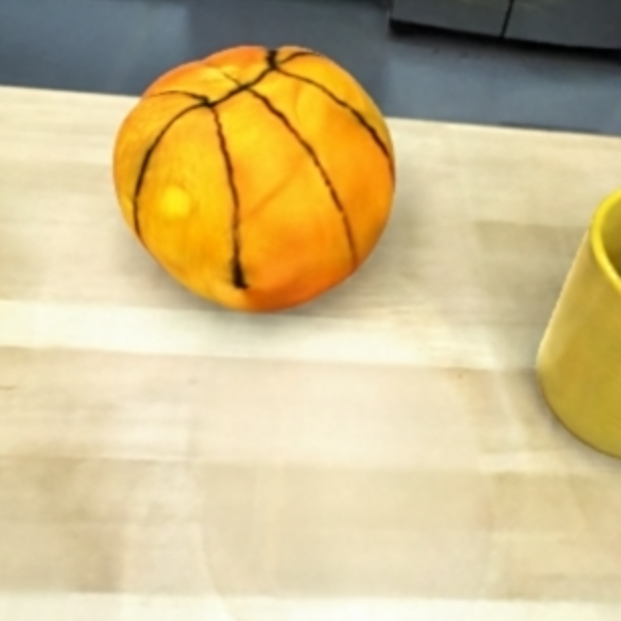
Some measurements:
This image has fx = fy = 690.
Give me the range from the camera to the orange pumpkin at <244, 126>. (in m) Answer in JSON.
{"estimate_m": 0.292}
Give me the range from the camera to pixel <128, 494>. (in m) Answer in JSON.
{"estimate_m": 0.307}
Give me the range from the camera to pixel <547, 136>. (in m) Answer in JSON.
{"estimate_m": 0.461}
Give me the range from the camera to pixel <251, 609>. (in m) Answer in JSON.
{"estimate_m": 0.281}
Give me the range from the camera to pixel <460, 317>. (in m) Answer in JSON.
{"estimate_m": 0.364}
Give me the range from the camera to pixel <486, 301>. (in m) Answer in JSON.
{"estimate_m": 0.371}
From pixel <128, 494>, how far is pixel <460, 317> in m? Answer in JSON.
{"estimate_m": 0.178}
